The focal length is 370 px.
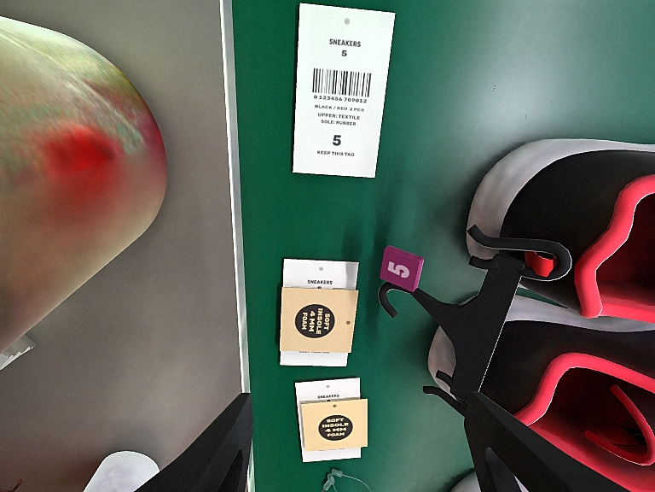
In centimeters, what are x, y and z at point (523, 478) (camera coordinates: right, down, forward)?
(4.4, 5.2, 8.1)

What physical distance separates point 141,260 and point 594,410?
0.323m

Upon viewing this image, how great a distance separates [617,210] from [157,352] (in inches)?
9.69

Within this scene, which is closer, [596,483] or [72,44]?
[596,483]

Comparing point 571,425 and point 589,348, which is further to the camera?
point 571,425

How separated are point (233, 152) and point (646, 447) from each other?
0.293 m

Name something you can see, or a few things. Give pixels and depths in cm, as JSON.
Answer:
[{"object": "white barcode tag", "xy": [327, 117], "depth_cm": 19.3}, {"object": "beige card", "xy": [302, 325], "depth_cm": 23.8}]

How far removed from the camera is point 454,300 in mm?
244

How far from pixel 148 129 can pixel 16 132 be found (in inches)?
3.01

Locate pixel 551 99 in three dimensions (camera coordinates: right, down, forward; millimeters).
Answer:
(122, -80, 199)

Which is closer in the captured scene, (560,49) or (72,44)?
(72,44)

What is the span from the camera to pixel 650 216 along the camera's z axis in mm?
207

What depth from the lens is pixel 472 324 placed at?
0.582 feet

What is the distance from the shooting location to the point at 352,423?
27.3 cm

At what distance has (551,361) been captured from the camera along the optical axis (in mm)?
194

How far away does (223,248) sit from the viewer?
20.0 cm

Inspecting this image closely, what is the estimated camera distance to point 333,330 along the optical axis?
0.240 m

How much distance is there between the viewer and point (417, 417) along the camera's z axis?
0.927 feet
